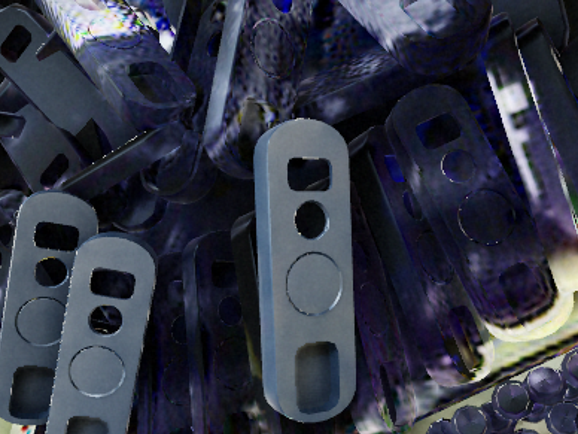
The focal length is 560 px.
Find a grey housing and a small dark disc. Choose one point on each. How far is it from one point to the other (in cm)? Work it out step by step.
Grey housing: at (294, 385), depth ≈ 16.6 cm
Small dark disc: at (508, 394), depth ≈ 17.8 cm
Difference in the image plane ≈ 6.9 cm
Depth difference = 17.8 − 16.6 = 1.2 cm
Distance = √(difference in the image plane² + depth difference²) = √(6.9² + 1.2²) = 7.0 cm
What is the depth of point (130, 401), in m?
0.20
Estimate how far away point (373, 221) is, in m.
0.18
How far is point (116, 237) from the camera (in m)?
0.19
